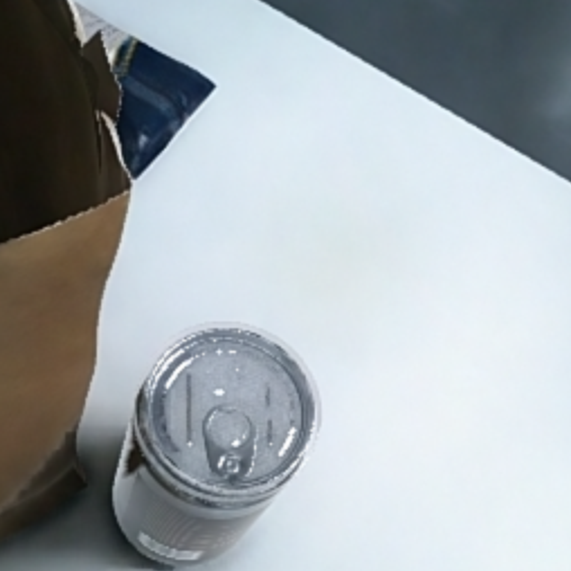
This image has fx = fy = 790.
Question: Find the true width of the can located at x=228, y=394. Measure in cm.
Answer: 6.7

